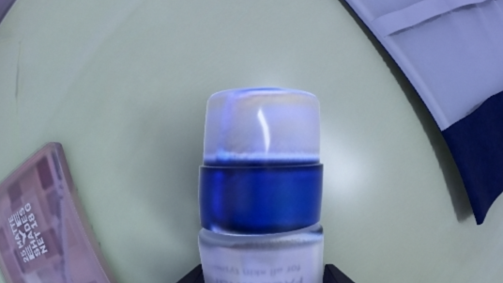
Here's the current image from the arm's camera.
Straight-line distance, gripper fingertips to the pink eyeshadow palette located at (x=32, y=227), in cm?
It measures 14.5 cm.
